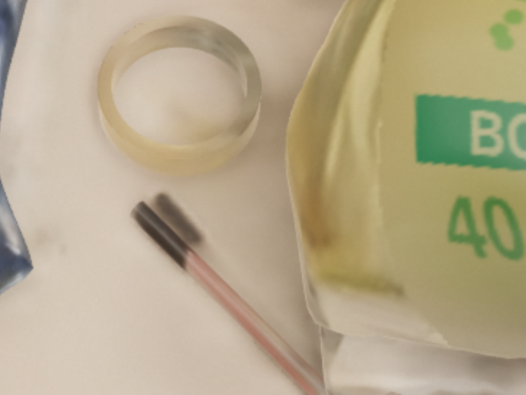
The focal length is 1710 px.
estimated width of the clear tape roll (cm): 9.1
